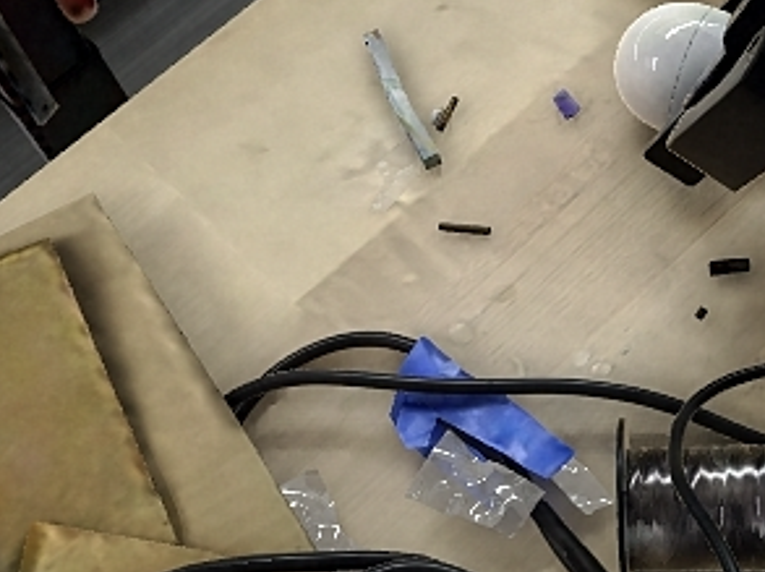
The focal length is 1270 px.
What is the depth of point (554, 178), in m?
0.471
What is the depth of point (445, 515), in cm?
41.6
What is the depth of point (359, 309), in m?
0.461
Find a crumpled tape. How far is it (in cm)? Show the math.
Location: (452, 487)
Opposite edges: (477, 523), (518, 404)
Size in the image = √((518 - 477)² + (523 - 404)²) = 126 px
True size ≈ 4.1 cm
Depth = focal length × true size / size in the image = 1270 × 4.1 / 126 = 41.3 cm
